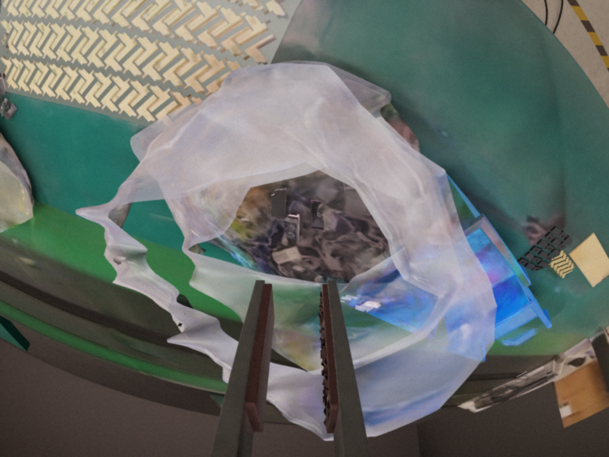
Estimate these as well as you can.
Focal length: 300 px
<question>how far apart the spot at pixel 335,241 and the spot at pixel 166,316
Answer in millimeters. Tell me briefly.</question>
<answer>approx 378 millimetres</answer>
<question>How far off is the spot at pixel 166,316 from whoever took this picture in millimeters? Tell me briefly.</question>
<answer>Roughly 451 millimetres from the viewpoint.</answer>
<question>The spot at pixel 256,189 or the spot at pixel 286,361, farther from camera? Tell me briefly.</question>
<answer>The spot at pixel 286,361 is further away.</answer>
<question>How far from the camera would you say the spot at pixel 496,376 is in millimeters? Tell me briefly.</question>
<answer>About 825 millimetres.</answer>
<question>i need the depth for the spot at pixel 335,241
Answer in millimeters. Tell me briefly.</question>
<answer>Roughly 203 millimetres.</answer>
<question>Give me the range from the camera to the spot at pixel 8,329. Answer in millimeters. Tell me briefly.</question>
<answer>About 665 millimetres from the camera.</answer>
